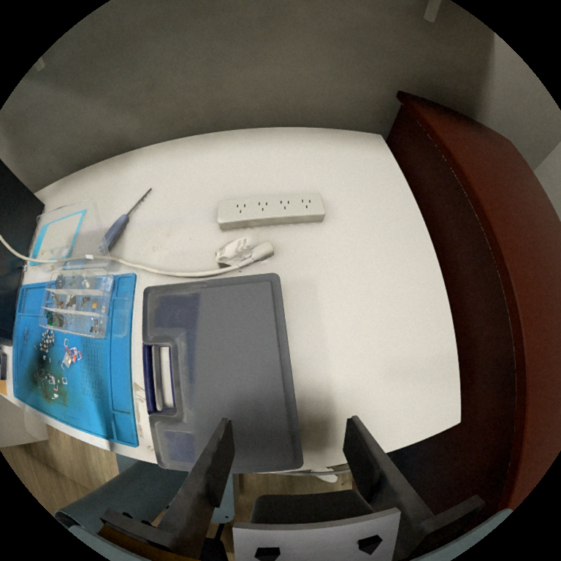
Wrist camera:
camera range to the clear compartment box at (92, 287): 0.30 m.
lens-to-crumpled white label at (241, 253) distance: 0.35 m.
the blue silicone mat at (88, 390) distance from lens: 0.26 m.
farther of pixel (191, 405) and the white cable at (258, 250): The white cable at (258, 250).
the clear compartment box at (92, 287) ↔ the crumpled white label at (241, 253) distance: 0.28 m.
